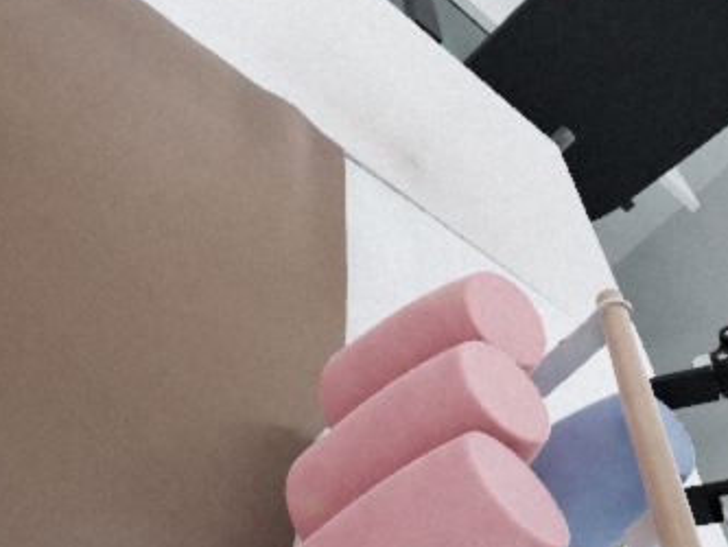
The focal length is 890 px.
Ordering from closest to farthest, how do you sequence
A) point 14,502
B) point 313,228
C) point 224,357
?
point 14,502
point 224,357
point 313,228

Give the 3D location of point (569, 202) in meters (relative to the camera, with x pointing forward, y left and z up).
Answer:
(1.353, -0.313, 0.107)

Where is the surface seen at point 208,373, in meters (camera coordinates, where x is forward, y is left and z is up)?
(0.502, 0.087, -0.056)

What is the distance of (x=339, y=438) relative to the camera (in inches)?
15.08

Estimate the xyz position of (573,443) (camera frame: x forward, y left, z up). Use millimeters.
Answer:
(446, -107, -86)

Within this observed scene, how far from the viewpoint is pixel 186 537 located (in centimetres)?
40.9

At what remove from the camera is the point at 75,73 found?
63.3cm

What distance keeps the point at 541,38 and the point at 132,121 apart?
3.732 ft

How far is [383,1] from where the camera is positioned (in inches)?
55.26

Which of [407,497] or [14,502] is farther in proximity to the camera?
[14,502]

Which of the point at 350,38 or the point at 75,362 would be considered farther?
the point at 350,38

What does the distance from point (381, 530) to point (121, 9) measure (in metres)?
0.574

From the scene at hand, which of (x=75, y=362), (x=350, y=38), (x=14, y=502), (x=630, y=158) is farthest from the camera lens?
(x=630, y=158)

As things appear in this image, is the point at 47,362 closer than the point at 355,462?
No

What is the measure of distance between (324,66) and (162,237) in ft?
1.596

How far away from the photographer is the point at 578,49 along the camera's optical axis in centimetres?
162.8

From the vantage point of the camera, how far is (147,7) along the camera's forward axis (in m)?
0.781

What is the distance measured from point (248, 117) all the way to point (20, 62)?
21.4 centimetres

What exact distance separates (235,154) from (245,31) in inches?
9.68

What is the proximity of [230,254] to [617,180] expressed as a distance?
135.3 centimetres

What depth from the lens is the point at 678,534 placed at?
0.323 metres

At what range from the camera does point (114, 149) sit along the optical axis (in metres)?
0.598

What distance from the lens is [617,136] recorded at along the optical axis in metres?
1.738
